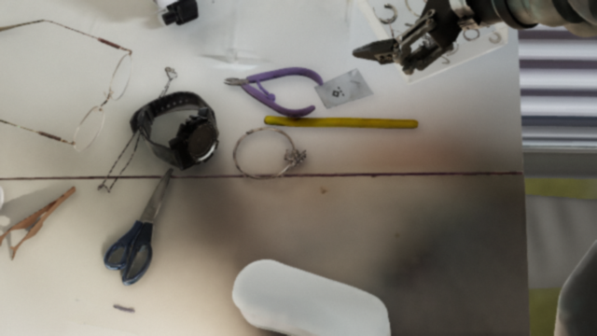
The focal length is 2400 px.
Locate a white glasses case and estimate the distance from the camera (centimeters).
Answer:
(284, 289), 237.4 centimeters

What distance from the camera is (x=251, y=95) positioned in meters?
2.55

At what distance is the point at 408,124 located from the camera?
2527 millimetres

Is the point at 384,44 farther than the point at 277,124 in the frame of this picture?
No

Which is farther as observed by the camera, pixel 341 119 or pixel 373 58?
pixel 341 119

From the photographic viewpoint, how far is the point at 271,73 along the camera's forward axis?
2.56 meters

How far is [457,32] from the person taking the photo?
231.0 centimetres

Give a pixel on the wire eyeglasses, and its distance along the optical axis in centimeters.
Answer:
[122,75], 254.6 centimeters

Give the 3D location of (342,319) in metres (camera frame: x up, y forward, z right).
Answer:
(-0.148, 2.351, 0.043)

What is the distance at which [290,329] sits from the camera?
2378mm

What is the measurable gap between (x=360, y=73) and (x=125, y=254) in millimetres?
331

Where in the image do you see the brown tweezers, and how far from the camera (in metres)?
(30, 219), 2.468 metres

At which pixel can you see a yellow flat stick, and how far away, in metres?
(394,122), 2.529 metres

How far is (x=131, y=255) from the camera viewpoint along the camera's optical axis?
2.44m

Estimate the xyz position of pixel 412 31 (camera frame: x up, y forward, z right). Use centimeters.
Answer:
(13.2, 231.5, 11.0)

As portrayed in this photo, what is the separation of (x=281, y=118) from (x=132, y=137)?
0.16 m

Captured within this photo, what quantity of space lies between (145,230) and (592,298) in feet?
2.32

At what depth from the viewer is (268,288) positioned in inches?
93.46

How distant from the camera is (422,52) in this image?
2330mm

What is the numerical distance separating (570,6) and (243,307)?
1.452ft

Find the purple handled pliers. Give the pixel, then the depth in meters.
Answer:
(266, 77), 2.561 meters

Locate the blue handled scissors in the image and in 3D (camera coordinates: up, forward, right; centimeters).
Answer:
(143, 234), at (-6.8, 245.4, -15.9)
